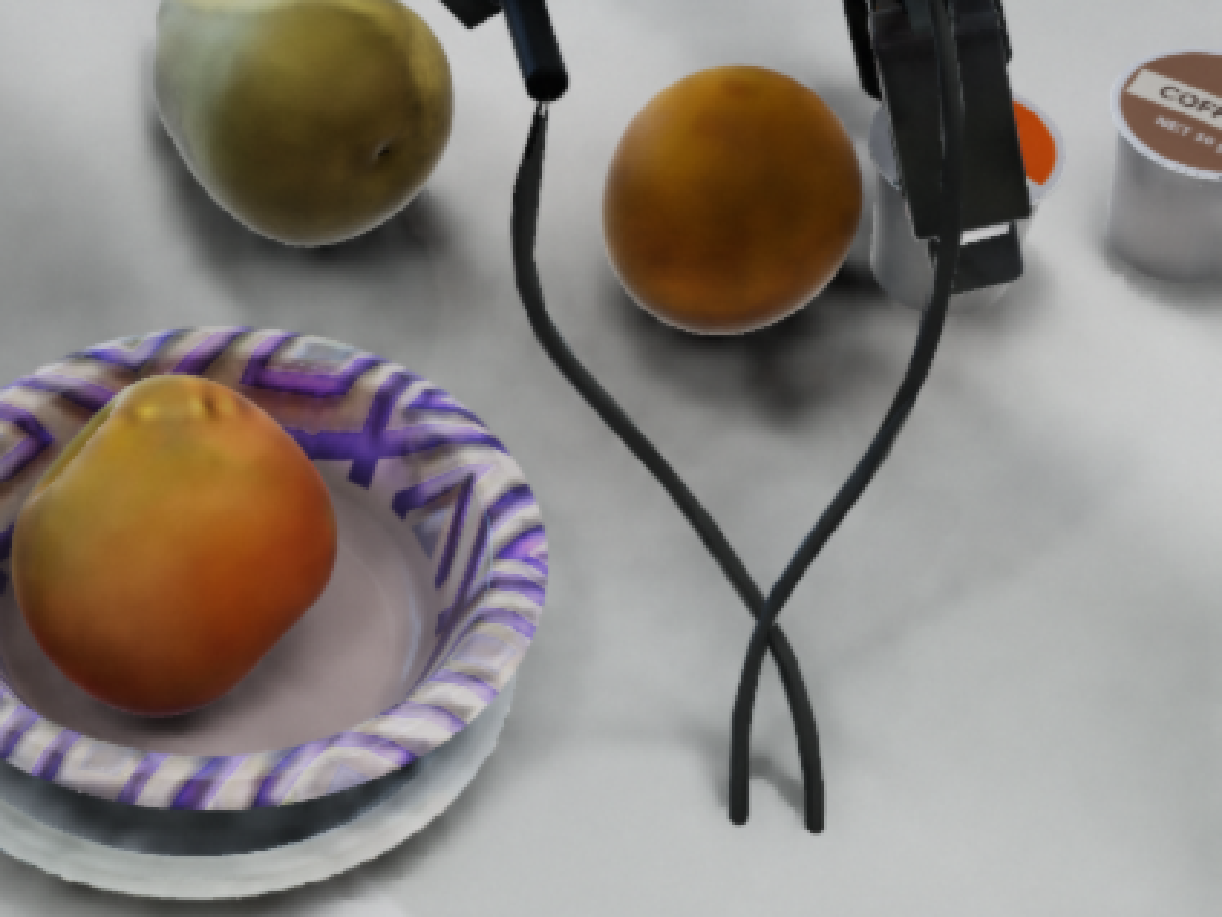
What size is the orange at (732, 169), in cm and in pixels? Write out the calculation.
True span ≈ 6.7 cm
Edges: (732, 67), (732, 333)
Apparent span = 333 − 67 = 266 px
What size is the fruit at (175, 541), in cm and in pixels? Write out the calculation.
True span ≈ 7.5 cm
Edges: (54, 663), (285, 432)
Apparent span = √((285 − 54)² + (663 − 432)²) = 327 px
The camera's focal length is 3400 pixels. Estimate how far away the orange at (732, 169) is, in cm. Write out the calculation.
Distance = focal length × true span / apparent span = 3400 × 6.7 / 266 = 85.6 cm
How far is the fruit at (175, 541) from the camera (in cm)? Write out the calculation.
Distance = focal length × true span / apparent span = 3400 × 7.5 / 327 = 78.0 cm
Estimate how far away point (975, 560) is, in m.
0.825
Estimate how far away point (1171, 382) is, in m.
0.862
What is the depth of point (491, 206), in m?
0.909
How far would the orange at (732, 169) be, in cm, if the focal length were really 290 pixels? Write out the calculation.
Distance = focal length × true span / apparent span = 290 × 6.7 / 266 = 7.3 cm
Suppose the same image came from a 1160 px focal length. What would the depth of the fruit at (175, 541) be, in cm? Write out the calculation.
Distance = focal length × true span / apparent span = 1160 × 7.5 / 327 = 26.6 cm
